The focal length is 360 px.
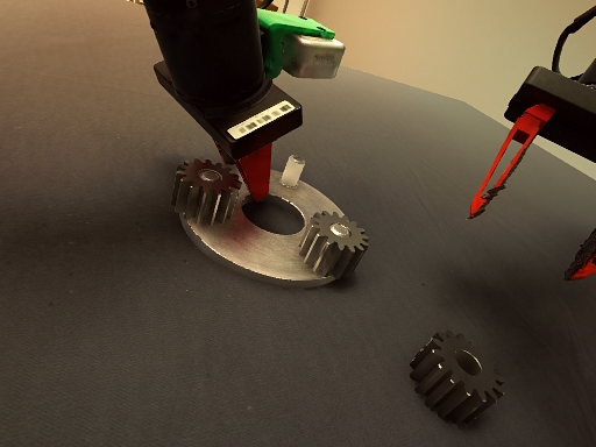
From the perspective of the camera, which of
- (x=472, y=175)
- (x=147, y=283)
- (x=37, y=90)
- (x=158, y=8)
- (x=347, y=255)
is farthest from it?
(x=472, y=175)

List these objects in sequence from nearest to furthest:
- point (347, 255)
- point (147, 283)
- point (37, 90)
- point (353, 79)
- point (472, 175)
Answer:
point (147, 283) → point (347, 255) → point (37, 90) → point (472, 175) → point (353, 79)

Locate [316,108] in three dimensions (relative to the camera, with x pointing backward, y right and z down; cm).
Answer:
(-55.6, 2.8, -17.8)

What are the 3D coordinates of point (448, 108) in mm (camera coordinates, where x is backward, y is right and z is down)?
(-1004, 422, -321)

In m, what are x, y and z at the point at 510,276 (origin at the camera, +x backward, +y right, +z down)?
(-0.344, 0.204, 0.051)

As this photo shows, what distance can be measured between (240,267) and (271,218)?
0.073m

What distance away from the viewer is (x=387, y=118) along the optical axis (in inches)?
26.34

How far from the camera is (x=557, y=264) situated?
0.406 m

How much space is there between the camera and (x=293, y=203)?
295 millimetres

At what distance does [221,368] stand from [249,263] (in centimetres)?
6.7

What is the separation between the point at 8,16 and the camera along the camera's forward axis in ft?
1.366

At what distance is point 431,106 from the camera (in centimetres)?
93.5

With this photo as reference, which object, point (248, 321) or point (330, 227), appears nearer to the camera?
point (248, 321)

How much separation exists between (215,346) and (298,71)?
0.576 feet

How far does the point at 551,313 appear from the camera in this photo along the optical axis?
1.037 ft

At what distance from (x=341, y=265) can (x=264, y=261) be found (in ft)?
0.163

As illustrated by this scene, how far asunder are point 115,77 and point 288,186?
0.239 m

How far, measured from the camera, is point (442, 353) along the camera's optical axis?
0.632ft

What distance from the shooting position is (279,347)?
0.624 ft

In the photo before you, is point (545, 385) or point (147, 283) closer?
point (147, 283)

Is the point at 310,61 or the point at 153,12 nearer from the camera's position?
the point at 153,12

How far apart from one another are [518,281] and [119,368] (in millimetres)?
344

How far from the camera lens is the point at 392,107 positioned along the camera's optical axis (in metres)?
0.759
